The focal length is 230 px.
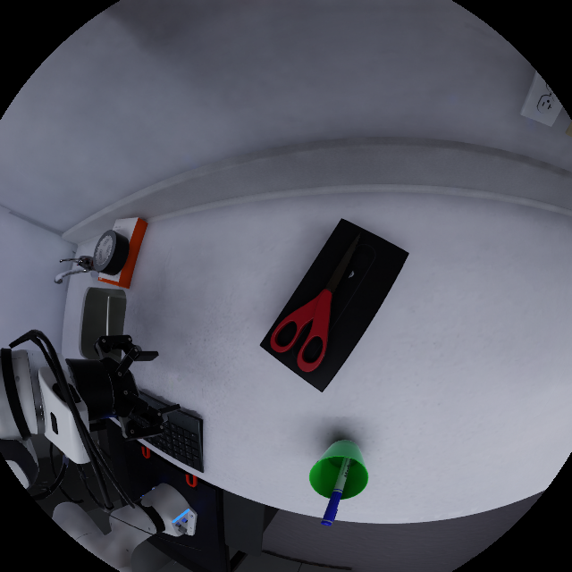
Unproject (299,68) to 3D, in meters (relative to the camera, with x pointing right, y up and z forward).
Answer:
(0.016, 0.252, 0.178)

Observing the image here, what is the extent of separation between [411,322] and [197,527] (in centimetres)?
83.8

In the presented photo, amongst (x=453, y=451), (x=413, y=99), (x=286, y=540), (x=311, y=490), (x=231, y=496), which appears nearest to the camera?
(x=413, y=99)

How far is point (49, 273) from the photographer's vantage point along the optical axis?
0.632 meters

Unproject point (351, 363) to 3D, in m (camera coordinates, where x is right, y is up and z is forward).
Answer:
(0.098, -0.115, 0.317)

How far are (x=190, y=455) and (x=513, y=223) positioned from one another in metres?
0.776

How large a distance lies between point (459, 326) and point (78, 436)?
1.543 feet

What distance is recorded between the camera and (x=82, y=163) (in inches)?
11.94

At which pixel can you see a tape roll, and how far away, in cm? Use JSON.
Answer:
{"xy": [115, 244], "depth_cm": 44.8}

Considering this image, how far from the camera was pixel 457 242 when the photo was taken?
0.297 meters

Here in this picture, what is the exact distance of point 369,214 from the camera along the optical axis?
357mm

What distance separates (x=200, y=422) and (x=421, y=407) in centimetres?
38.8

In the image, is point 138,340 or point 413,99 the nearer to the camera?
point 413,99

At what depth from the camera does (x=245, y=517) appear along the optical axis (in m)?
0.377

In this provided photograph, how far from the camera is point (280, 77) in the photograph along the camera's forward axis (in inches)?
7.58

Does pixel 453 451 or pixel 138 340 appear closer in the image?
pixel 453 451

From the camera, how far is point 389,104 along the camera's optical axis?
207 millimetres

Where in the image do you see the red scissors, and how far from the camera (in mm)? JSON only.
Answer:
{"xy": [308, 314], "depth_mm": 265}

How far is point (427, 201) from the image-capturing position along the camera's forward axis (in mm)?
326
